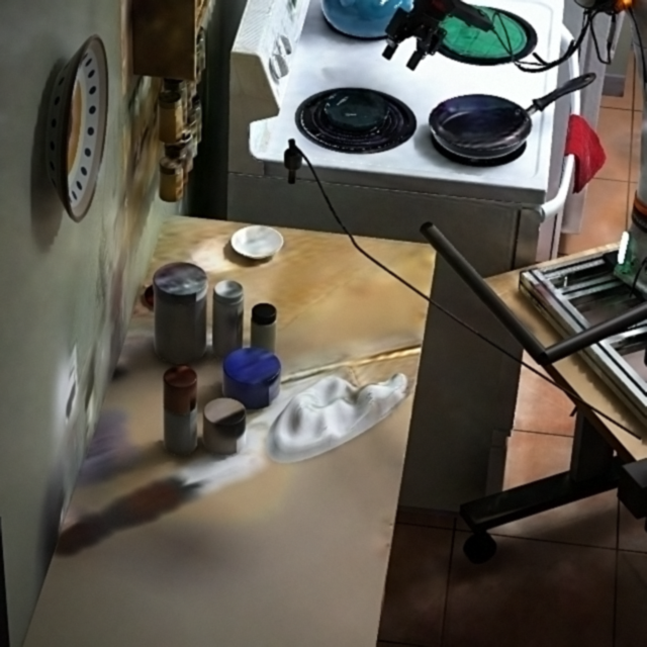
Estimate the camera's range to the spot at (66, 494). Roughly is fine. Answer in a sentence. -> The image puts the spot at (66, 494) at a depth of 11 ft.
What depth does the camera see the blue tub seen at (253, 380) at? Roughly is fine. Answer in a sentence. -> In camera coordinates, the blue tub seen at (253, 380) has a depth of 12 ft.
Could you check if the crumpled paper towel seen at (304, 423) is closer to the camera than 20 ft? -> yes
Along the viewing direction, how far away is the slim grey jar seen at (233, 320)? Roughly is fine. Answer in a sentence. -> Relative to the camera, the slim grey jar seen at (233, 320) sits at a depth of 12 ft.
From this vantage point, how far off is the black frying pan seen at (510, 121)? Roughly is fine. Answer in a sentence. -> The camera is separated from the black frying pan seen at (510, 121) by 14 ft.
Tell me how far into the scene the large grey cylindrical container seen at (174, 317) sits, measured from the camera. Roughly is fine. Answer in a sentence. -> From the viewpoint of this photo, the large grey cylindrical container seen at (174, 317) is 12 ft away.
